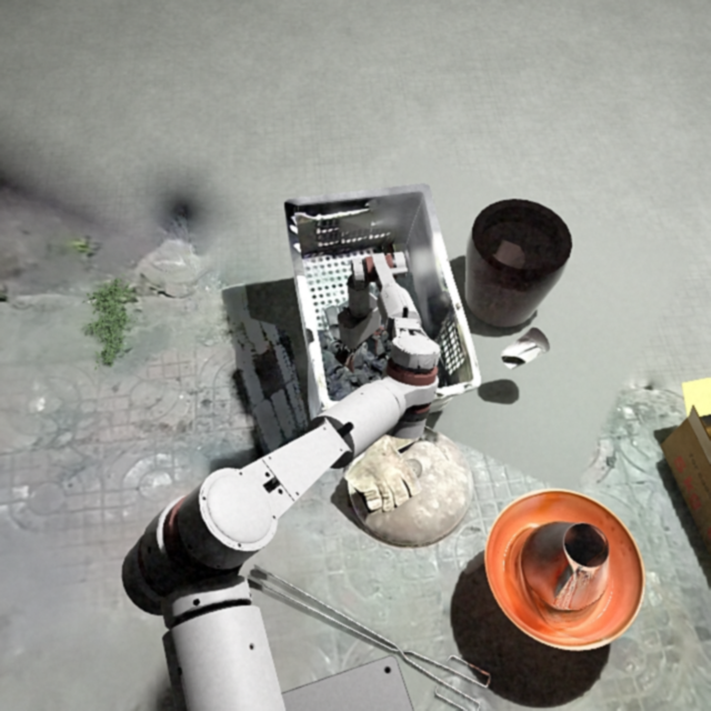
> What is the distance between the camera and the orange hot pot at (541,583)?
1.45 m
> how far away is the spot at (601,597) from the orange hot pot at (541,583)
0.17 m
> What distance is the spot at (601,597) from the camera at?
1.52 m
